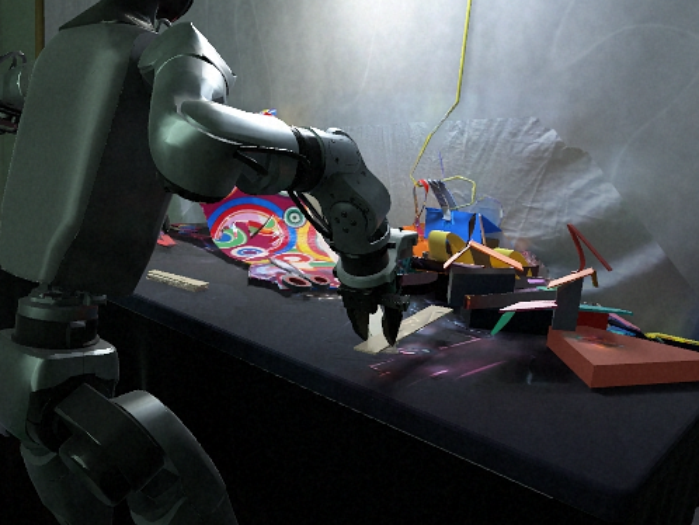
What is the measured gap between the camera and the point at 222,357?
3.005ft

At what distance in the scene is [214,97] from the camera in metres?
0.58

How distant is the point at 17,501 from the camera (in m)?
1.61

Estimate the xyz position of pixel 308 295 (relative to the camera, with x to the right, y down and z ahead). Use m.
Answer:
(-0.069, 0.055, 1.137)

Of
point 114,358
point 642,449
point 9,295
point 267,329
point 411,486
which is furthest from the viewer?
point 9,295

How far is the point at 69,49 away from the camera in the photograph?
0.74 metres

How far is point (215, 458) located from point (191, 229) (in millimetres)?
816

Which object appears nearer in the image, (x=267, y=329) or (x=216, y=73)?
(x=216, y=73)

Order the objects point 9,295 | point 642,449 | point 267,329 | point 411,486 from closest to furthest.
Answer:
1. point 642,449
2. point 411,486
3. point 267,329
4. point 9,295

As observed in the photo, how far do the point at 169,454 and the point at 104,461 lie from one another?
69mm

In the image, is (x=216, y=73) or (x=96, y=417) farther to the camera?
(x=96, y=417)

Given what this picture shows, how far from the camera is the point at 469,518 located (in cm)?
66.8

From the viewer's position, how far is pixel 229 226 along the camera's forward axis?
1453mm

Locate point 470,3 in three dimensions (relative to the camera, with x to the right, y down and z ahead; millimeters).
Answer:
(213, -454, 1196)

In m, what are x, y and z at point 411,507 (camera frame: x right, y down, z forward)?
(0.066, 0.258, 0.717)

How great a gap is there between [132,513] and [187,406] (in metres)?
0.21

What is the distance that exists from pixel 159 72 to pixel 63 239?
207mm

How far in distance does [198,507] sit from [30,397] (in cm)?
22.1

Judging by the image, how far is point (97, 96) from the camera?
2.265 feet

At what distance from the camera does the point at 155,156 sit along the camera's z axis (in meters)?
0.53

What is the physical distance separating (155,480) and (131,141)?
0.38 metres

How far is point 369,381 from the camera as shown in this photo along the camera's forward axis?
774 millimetres

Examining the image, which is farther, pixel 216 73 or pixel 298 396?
pixel 298 396
